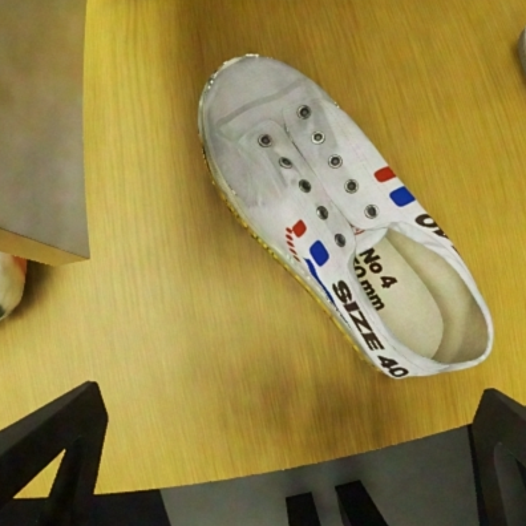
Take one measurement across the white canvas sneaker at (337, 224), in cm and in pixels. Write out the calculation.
Real size ≈ 8.9 cm
Endpoints: (284, 268), (396, 176)
Size in the image = √((396 − 284)² + (268 − 176)²) = 145 px
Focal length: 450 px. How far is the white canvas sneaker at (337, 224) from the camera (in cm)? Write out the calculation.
Distance = focal length × real size ÷ size in the image = 450 × 8.9 ÷ 145 = 27.6 cm
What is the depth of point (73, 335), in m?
0.285
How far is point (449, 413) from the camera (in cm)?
29.9
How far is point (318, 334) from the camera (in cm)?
29.7
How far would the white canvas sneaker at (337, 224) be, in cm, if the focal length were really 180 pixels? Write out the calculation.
Distance = focal length × real size ÷ size in the image = 180 × 8.9 ÷ 145 = 11.0 cm
